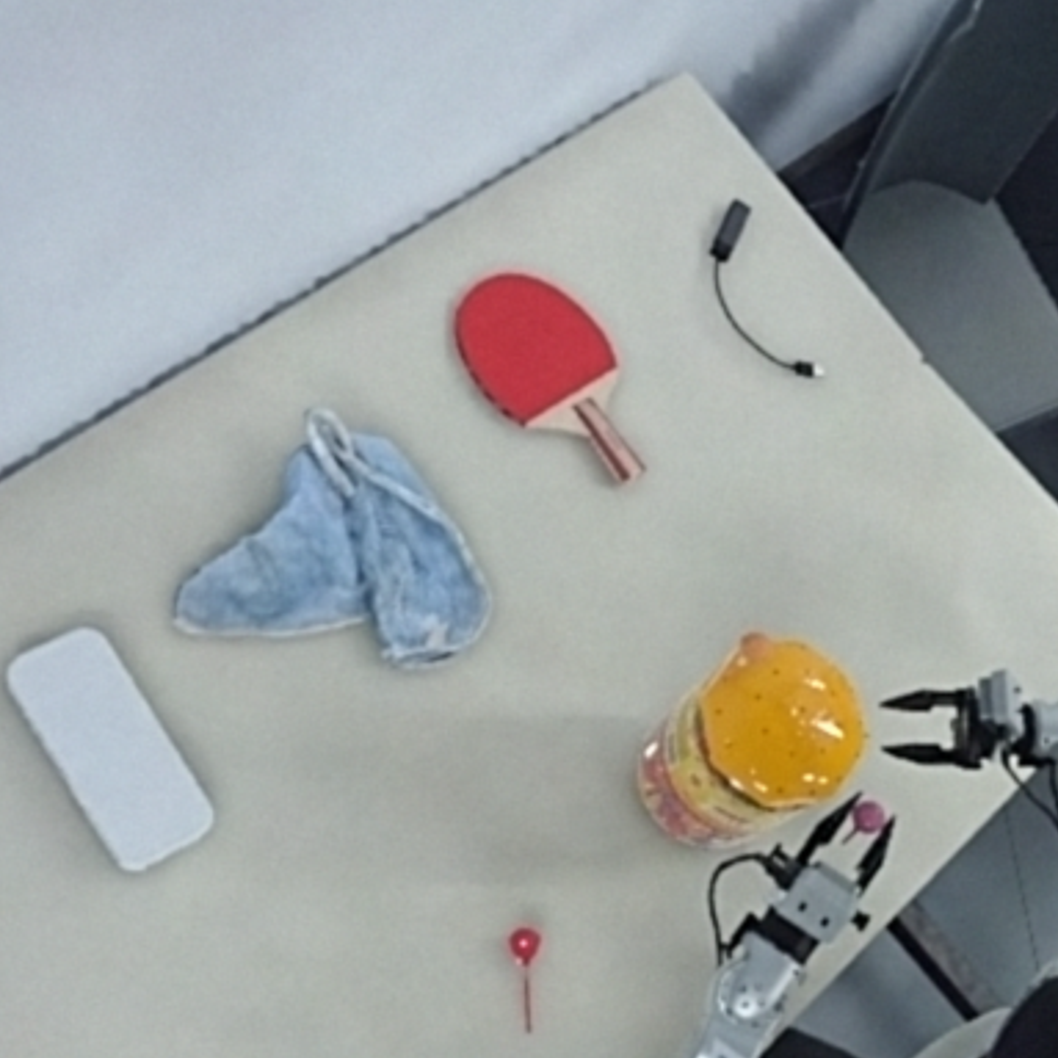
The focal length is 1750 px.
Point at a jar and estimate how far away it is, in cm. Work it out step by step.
Location: (694, 808)
Opposite edges: (669, 710), (750, 839)
Size in pixels = sqrt((750 - 669)^2 + (839 - 710)^2) = 152 px
True size: about 13.9 cm
Depth = focal length * true size / size in pixels = 1750 * 13.9 / 152 = 160.0 cm
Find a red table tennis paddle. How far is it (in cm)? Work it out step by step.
Location: (537, 377)
Opposite edges: (470, 287), (632, 449)
Size in pixels = sqrt((632 - 470)^2 + (449 - 287)^2) = 229 px
True size: about 22.7 cm
Depth = focal length * true size / size in pixels = 1750 * 22.7 / 229 = 173.5 cm
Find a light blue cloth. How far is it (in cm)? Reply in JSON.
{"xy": [346, 573], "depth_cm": 157.1}
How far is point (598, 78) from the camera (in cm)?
180.6
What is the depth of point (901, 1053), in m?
2.559
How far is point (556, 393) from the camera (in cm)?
172.9
